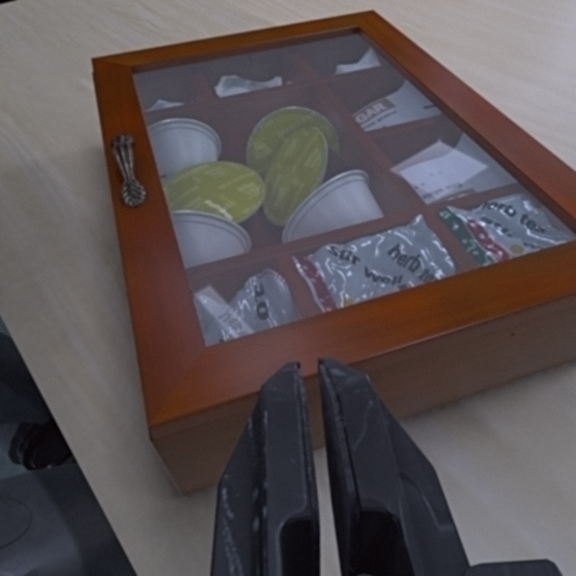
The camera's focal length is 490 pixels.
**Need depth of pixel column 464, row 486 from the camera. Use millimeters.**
Seen from the camera, pixel column 464, row 486 lies at a depth of 183 millimeters.

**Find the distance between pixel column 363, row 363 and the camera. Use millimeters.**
The range from the camera to pixel column 363, row 363 is 154 millimeters.

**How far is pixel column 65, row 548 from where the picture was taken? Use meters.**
Pixel column 65, row 548 sits 0.234 meters from the camera.

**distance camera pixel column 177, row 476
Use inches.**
The camera sees pixel column 177, row 476 at a depth of 6.7 inches.

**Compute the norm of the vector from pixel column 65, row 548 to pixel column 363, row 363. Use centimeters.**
The actual distance between pixel column 65, row 548 and pixel column 363, row 363 is close to 18.3 centimeters.

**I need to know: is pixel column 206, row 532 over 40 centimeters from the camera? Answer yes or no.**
no

